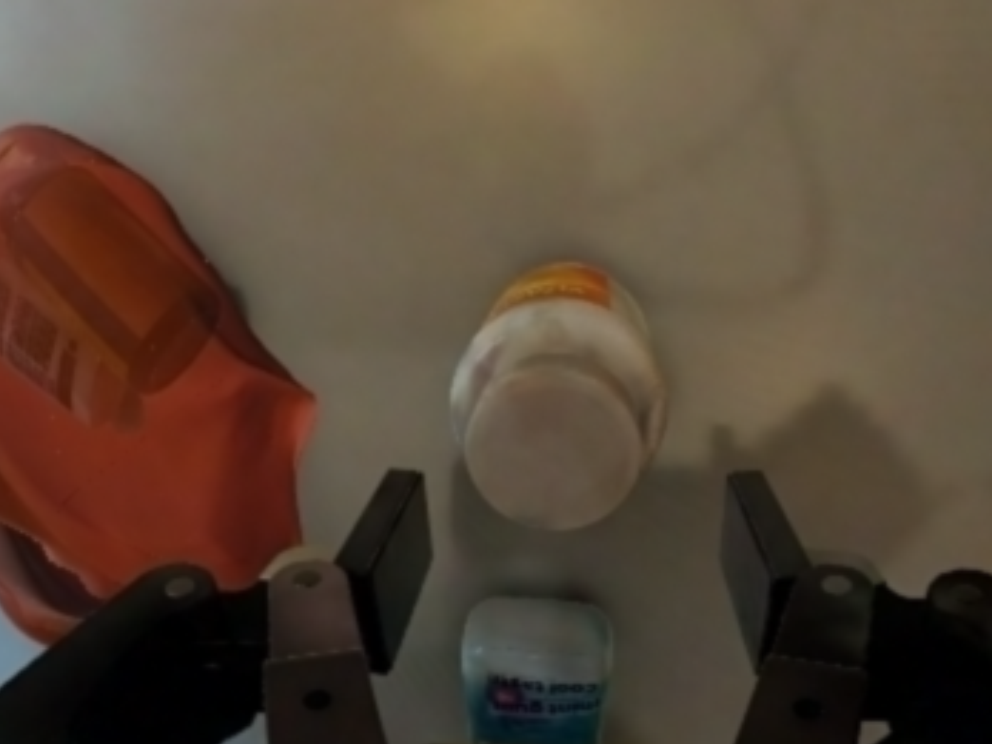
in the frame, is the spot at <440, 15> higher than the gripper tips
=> yes
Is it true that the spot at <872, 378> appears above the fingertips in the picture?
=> yes
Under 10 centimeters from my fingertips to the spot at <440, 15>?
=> no
